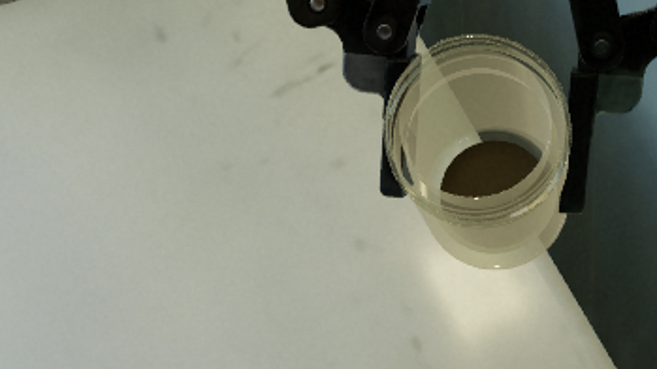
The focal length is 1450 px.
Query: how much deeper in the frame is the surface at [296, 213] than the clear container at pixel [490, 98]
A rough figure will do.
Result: My estimate is 22 cm.
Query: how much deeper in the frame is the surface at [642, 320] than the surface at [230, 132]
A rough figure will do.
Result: My estimate is 20 cm.
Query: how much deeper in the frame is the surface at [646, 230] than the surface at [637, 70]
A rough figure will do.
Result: My estimate is 40 cm.
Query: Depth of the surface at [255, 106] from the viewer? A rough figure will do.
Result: 65 cm or so.
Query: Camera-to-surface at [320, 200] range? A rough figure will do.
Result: Around 62 cm.
